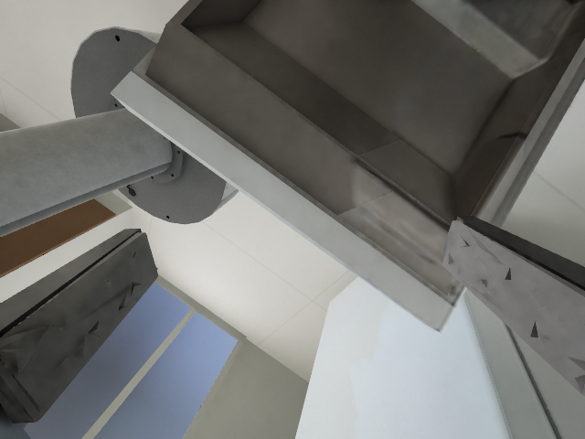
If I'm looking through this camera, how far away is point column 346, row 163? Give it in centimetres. approx. 24.2 centimetres
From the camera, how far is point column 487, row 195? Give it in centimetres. approx. 24.9 centimetres
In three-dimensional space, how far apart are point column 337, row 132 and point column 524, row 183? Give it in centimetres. approx. 25.9 centimetres
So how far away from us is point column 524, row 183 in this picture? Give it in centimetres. approx. 30.9 centimetres
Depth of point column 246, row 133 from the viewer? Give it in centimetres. approx. 26.5 centimetres
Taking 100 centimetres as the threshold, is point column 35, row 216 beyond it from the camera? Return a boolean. false
